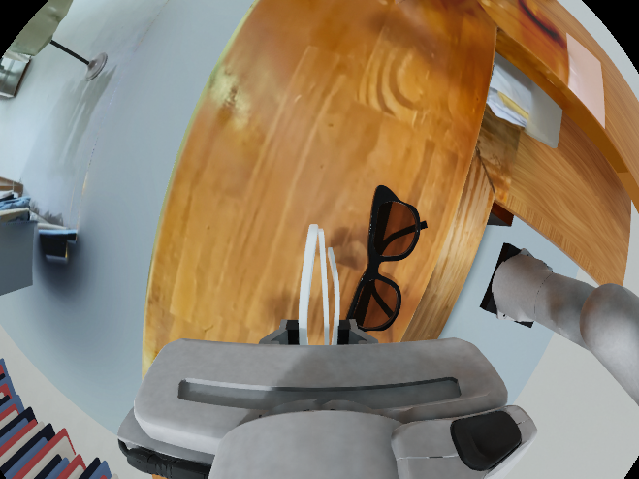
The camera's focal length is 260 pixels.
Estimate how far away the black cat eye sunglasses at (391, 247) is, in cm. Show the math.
Real size ≈ 14.4 cm
Edges: (372, 330), (402, 201)
Size in pixels = √((402 − 372)² + (330 − 201)²) = 132 px
Depth = focal length × real size ÷ size in pixels = 260 × 14.4 ÷ 132 = 28.4 cm
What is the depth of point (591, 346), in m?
0.186
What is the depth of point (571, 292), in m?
0.292
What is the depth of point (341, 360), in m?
0.135
